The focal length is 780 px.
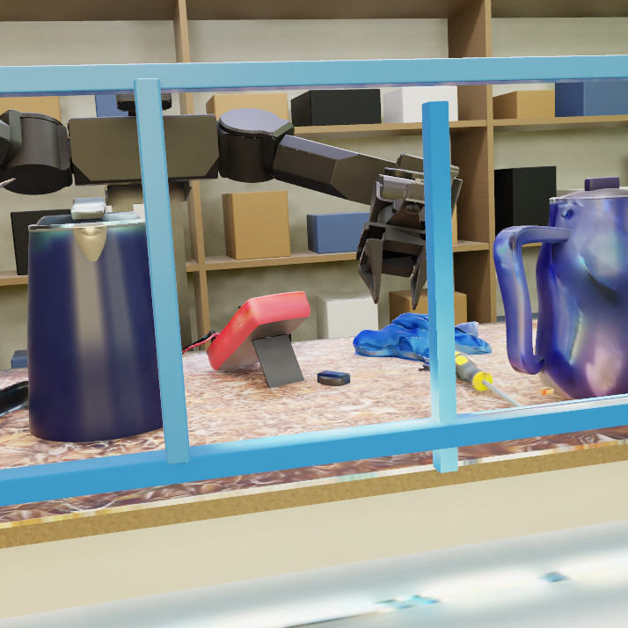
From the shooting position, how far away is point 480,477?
68.1cm

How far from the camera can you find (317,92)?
2655mm

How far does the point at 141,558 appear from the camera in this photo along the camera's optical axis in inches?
24.72

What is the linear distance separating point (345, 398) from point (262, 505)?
0.271 metres

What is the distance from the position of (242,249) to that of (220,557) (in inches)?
82.40

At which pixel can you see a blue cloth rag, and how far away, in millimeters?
(411, 328), 1104 millimeters

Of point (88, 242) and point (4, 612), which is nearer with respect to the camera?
point (4, 612)

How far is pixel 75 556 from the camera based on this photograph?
616mm

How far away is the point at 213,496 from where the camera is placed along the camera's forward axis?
62.5 cm

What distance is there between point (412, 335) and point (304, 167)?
1.520 feet

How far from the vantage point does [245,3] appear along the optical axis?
8.558 feet

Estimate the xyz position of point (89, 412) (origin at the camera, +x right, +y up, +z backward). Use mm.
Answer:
(-224, -99, -772)

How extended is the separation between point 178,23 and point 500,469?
7.335ft

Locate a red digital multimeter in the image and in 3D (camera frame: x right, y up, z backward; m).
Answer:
[254, 324], at (-0.072, -0.012, -0.941)

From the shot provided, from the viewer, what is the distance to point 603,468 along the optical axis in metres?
0.714

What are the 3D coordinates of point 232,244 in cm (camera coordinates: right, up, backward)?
(-28.6, 24.3, -272.8)

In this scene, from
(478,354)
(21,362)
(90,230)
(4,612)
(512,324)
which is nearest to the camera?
(4,612)

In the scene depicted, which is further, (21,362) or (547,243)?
(21,362)

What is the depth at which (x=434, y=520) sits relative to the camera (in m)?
0.682
